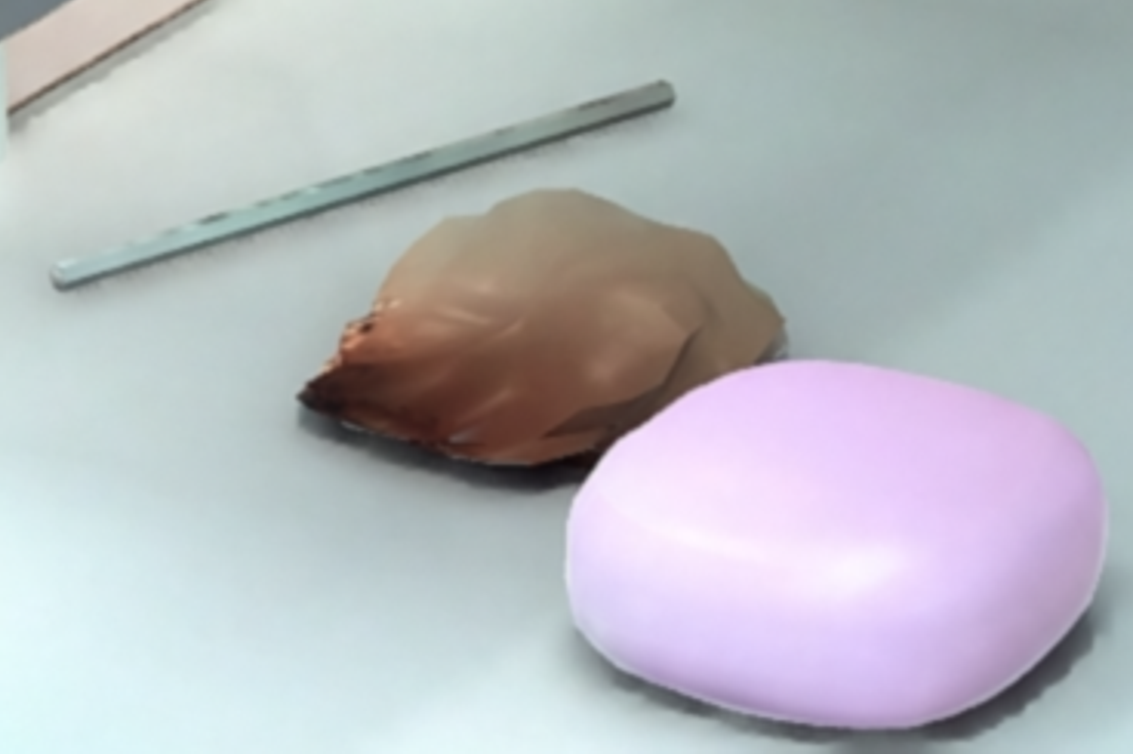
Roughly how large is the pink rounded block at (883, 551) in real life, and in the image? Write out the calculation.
True size ≈ 8.0 cm
Edge pixels: (573, 500), (1095, 587)
Size in the image = √((1095 − 573)² + (587 − 500)²) = 529 px
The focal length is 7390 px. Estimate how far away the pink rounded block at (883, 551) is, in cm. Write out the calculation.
Depth = focal length × true size ÷ size in the image = 7390 × 8.0 ÷ 529 = 111.8 cm
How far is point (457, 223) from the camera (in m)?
1.255
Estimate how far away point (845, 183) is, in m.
1.311
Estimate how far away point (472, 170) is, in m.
1.318
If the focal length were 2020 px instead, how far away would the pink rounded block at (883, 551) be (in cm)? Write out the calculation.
Depth = focal length × true size ÷ size in the image = 2020 × 8.0 ÷ 529 = 30.5 cm
